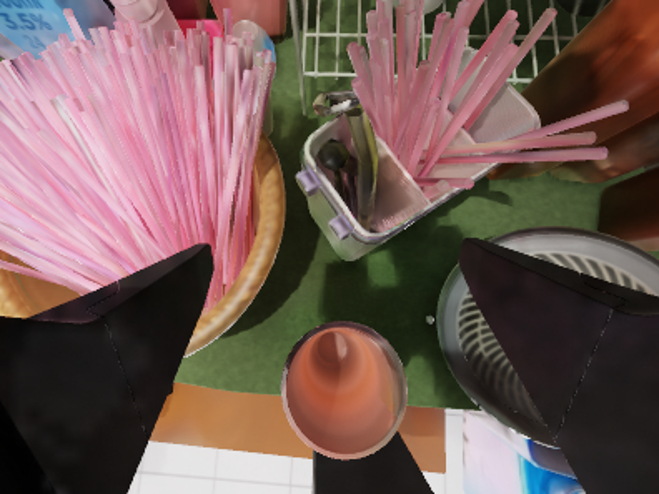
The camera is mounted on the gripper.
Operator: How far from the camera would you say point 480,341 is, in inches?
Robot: Looks like 13.0 inches.
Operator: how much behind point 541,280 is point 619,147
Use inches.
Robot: It's 10.1 inches deeper.
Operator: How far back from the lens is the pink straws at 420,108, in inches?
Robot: 9.7 inches.
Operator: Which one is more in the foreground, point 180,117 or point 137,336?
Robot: Looks like point 137,336.
